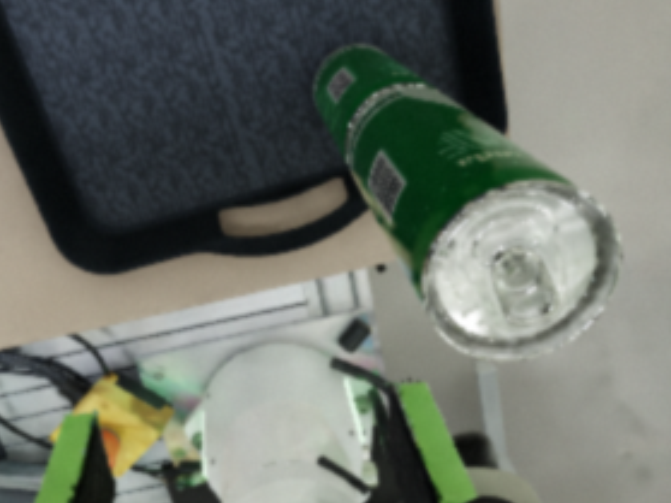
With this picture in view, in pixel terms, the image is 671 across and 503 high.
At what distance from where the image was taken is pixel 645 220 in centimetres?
155.4

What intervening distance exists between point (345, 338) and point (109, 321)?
23.3 centimetres

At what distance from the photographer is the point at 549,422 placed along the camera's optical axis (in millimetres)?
1743

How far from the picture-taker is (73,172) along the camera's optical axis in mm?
416

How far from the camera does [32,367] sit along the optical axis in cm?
61.7

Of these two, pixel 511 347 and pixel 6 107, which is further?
pixel 6 107

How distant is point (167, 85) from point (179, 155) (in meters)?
0.04

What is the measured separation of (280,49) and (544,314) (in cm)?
27.0

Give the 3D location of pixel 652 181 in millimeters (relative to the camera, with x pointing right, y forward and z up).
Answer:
(659, 1519, 147)

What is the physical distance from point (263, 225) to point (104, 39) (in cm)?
15.3

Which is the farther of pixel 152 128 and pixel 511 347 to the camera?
pixel 152 128

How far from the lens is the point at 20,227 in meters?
0.43

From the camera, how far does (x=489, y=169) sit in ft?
0.61

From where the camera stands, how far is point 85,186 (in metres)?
0.42

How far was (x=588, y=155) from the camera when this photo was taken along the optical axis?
1472mm

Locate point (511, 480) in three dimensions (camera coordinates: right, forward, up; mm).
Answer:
(32, 132, -43)
